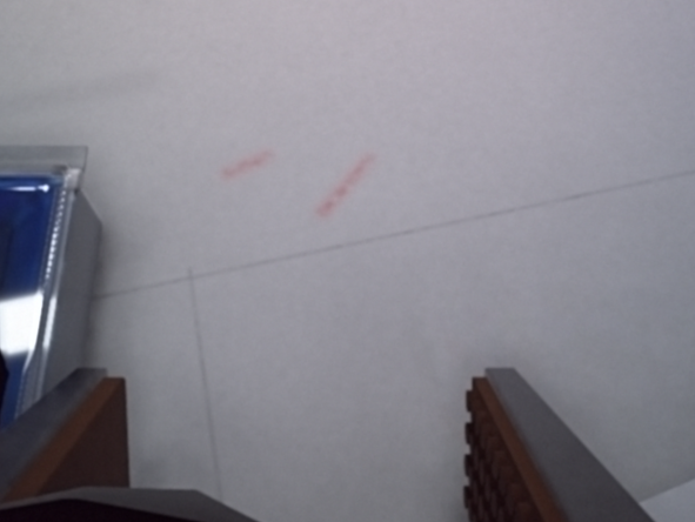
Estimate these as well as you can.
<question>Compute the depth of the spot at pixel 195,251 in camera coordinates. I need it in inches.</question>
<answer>5.7</answer>
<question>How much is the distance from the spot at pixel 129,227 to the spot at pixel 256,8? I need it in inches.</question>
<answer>2.2</answer>
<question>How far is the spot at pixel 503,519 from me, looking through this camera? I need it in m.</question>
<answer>0.090</answer>
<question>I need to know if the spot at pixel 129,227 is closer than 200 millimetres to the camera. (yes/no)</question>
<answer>yes</answer>
